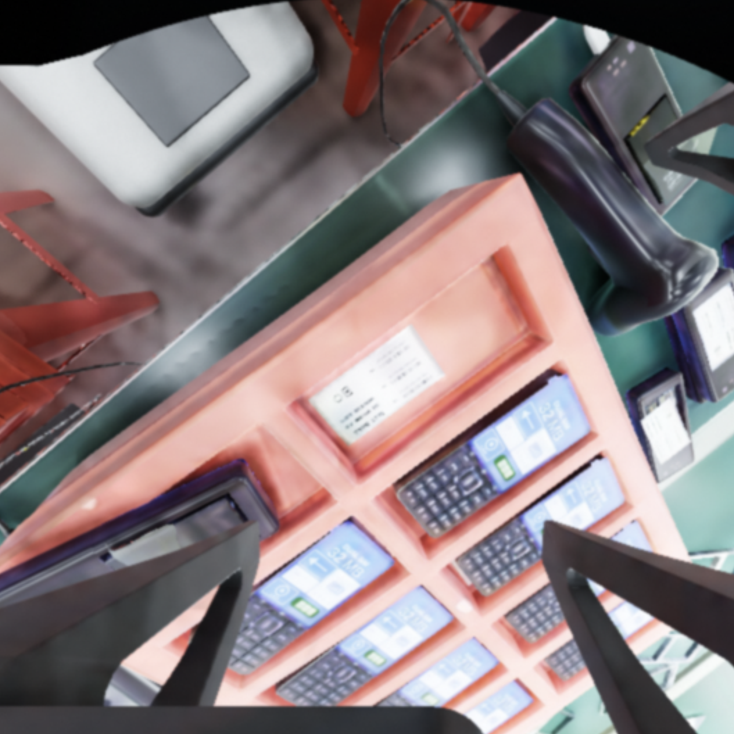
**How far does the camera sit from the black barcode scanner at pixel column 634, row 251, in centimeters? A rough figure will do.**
20

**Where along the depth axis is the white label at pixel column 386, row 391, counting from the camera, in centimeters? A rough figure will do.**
19

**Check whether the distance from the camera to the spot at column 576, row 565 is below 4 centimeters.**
no

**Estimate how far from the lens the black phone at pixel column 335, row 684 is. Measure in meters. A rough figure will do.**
0.24

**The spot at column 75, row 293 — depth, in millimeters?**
872

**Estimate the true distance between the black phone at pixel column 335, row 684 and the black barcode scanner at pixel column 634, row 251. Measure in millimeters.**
322

